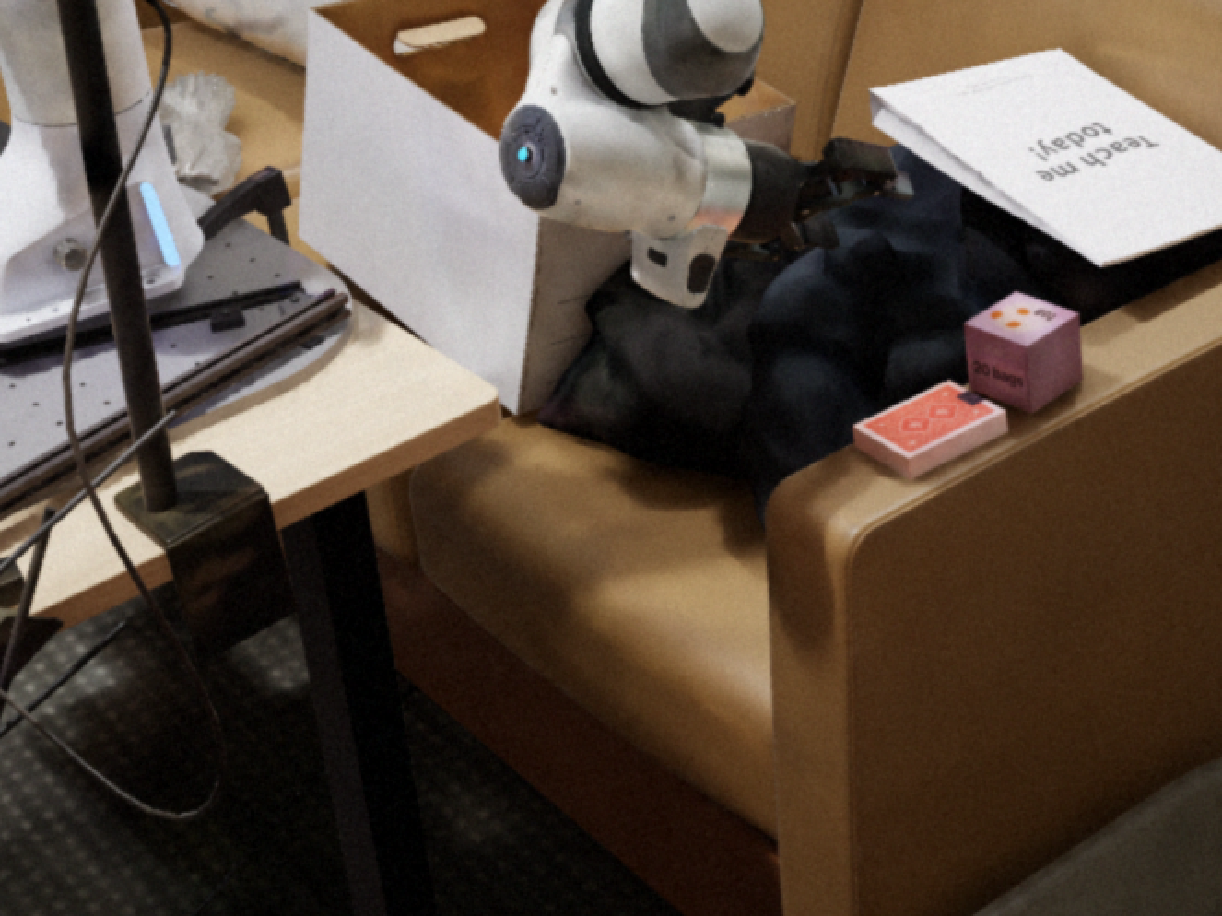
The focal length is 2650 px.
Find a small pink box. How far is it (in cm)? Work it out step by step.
Position in the image: (1018, 352)
Endpoints: (967, 355), (1081, 348)
Span in the image = sqrt((1081 - 967)^2 + (355 - 348)^2) = 114 px
Actual span: about 8.7 cm
Depth = focal length * actual span / span in the image = 2650 * 8.7 / 114 = 202.2 cm
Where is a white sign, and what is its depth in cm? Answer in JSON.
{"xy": [977, 120], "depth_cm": 226.8}
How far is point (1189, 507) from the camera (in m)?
2.139
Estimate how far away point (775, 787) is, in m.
2.152
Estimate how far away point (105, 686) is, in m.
3.003
